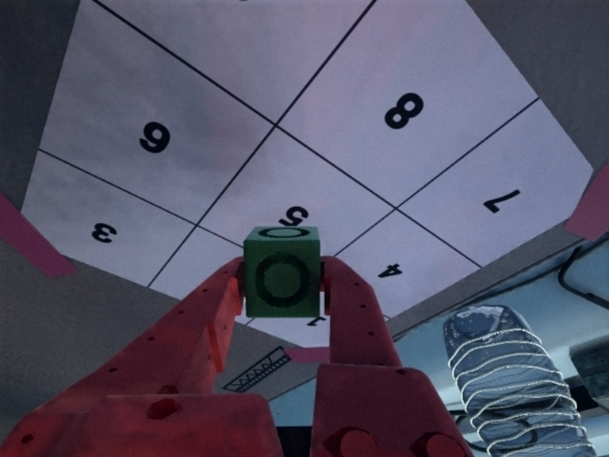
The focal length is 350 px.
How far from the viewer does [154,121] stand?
0.11m

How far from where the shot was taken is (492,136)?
0.387ft

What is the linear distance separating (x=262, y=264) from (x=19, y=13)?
0.09m

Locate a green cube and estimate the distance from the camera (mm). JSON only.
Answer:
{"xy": [295, 281], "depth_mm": 99}

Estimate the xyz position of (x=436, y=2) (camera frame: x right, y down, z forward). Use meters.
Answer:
(0.034, -0.059, 0.091)

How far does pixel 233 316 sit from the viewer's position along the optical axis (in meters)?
0.10

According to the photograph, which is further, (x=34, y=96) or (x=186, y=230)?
(x=186, y=230)

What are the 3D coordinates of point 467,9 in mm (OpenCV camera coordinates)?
(43, -58, 92)

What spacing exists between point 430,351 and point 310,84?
0.29m

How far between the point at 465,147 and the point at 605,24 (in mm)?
46

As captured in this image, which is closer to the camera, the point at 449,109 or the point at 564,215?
the point at 449,109

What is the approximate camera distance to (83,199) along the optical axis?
0.451ft

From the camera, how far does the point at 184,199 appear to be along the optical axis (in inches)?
5.41

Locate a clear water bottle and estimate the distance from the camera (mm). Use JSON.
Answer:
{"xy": [531, 386], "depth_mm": 208}

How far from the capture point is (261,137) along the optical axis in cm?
11.8

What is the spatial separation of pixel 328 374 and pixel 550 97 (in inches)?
4.42

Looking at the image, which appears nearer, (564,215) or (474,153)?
(474,153)

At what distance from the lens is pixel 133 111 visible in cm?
11.2

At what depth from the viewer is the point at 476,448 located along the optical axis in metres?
0.47
